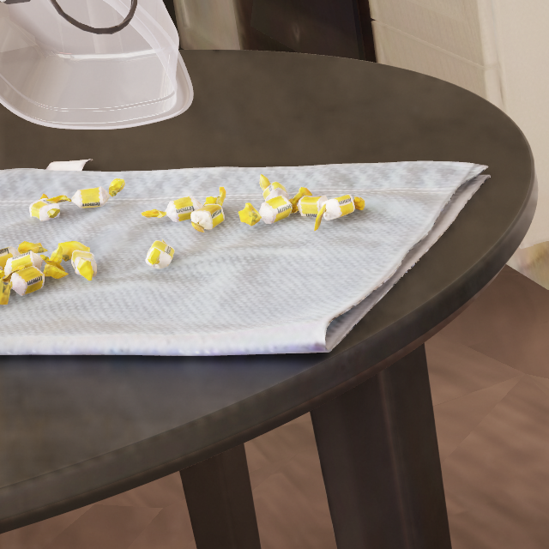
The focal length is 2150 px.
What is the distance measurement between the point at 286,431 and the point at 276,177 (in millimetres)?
1485

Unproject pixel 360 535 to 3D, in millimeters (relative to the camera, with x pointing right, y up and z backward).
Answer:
(55, -168, -1381)

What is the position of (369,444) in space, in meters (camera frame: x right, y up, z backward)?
(0.060, -0.107, -1.350)

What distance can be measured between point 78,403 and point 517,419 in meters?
1.779

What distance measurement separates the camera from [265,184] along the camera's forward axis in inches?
59.08

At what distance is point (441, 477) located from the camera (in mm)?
1398

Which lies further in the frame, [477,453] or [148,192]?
[477,453]

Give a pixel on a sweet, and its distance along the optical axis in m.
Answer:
[276,213], 1.438 m

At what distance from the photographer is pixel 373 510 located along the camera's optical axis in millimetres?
1368

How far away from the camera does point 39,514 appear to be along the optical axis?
1.133 m

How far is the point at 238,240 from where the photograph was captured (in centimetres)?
142.2

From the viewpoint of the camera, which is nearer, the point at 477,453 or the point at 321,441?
the point at 321,441

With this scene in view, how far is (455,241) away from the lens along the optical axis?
1.378 metres

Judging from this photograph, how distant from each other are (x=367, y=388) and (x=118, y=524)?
1502 mm

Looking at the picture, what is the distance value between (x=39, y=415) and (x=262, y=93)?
666 mm

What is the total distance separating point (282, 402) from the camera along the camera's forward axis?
1.197 m

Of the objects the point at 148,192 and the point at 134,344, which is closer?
the point at 134,344

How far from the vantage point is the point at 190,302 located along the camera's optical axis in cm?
132.5
